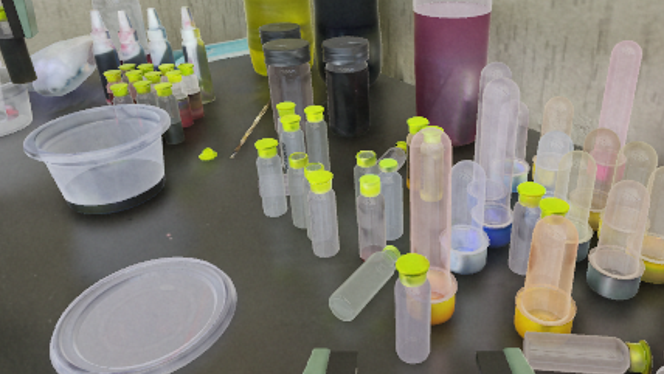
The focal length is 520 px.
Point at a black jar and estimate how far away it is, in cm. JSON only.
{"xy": [349, 98], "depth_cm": 50.6}
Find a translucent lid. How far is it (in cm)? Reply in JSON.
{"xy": [124, 343], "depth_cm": 28.9}
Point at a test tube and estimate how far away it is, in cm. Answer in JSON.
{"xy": [425, 236], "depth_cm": 27.2}
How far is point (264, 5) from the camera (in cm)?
64.8
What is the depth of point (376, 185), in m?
0.323
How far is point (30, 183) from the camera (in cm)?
45.4
